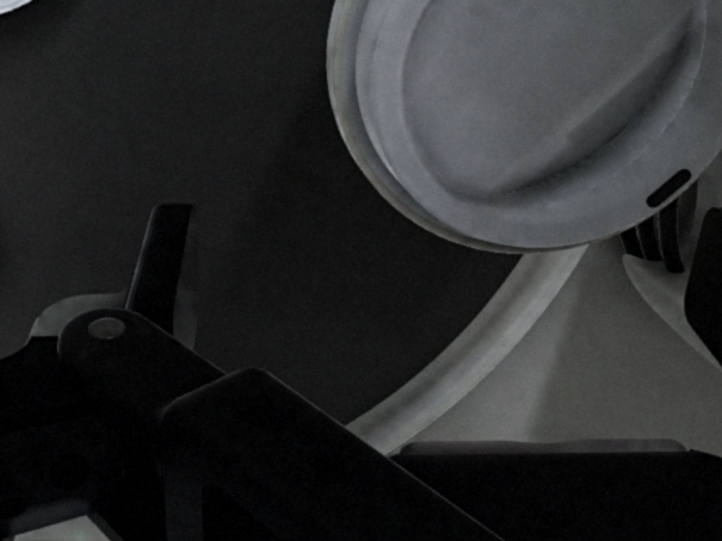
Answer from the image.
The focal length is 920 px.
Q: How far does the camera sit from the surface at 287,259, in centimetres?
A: Depth: 34.3 cm.
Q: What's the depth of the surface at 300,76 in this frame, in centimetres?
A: The depth is 31.1 cm.
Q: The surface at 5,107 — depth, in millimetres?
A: 308 mm.
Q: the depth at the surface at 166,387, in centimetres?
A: I'd say 10.0 cm.
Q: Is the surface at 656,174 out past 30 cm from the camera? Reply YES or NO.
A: NO
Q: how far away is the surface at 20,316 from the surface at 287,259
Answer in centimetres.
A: My estimate is 10.6 cm.
